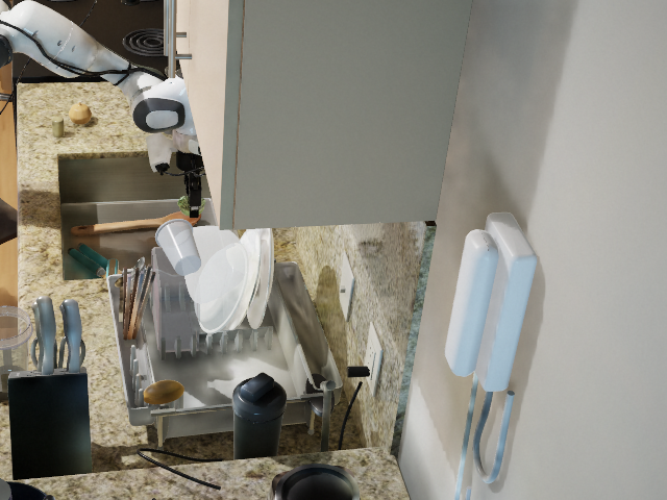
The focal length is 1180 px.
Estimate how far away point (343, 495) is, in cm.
177.5
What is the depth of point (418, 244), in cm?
177.4
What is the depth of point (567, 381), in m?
1.309
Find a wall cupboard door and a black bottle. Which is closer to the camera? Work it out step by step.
Wall cupboard door: pixel (218, 101), depth ≈ 161.1 cm
Black bottle: pixel (252, 406), depth ≈ 194.3 cm
Comparison: 161.1 < 194.3
Closer to the camera: wall cupboard door
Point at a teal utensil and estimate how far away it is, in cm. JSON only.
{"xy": [105, 265], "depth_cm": 277.7}
